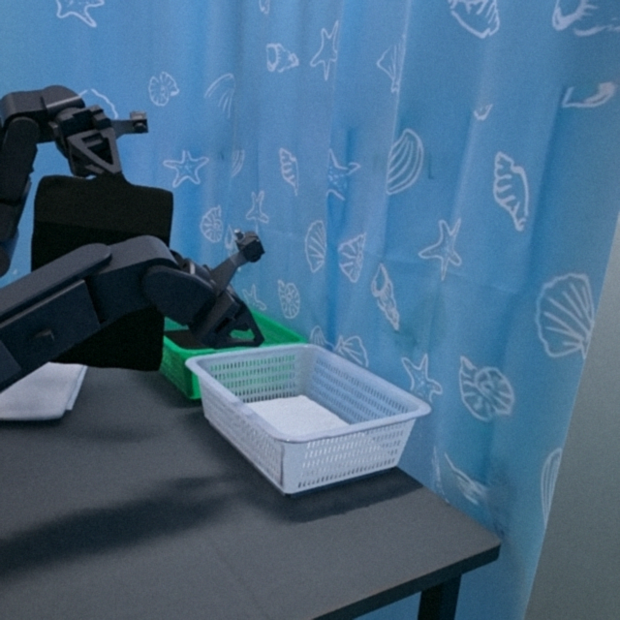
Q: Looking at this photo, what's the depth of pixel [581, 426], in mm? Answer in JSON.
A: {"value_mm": 1345}
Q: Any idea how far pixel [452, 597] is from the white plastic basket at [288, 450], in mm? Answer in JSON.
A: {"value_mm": 282}
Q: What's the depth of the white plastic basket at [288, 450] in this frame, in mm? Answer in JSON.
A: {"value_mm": 754}
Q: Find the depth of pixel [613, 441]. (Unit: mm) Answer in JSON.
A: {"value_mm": 1283}
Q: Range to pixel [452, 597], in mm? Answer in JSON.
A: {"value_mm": 761}
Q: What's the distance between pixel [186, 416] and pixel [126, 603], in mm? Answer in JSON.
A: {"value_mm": 448}
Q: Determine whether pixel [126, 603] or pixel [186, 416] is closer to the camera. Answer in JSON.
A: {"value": "pixel [126, 603]"}
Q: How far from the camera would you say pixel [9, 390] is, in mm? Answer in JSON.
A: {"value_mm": 984}
